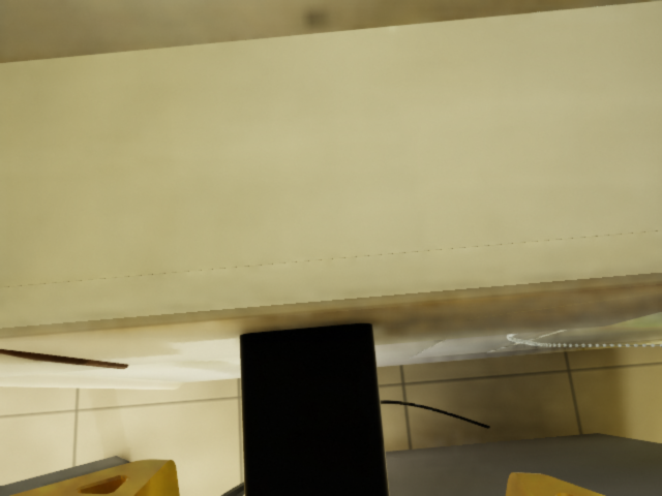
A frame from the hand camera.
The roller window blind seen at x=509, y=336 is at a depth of 35.4 cm.
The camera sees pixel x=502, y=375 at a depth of 127.4 cm.
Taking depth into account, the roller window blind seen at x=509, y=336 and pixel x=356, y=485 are 29.9 cm apart.
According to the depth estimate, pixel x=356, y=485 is 7.9 cm from the camera.
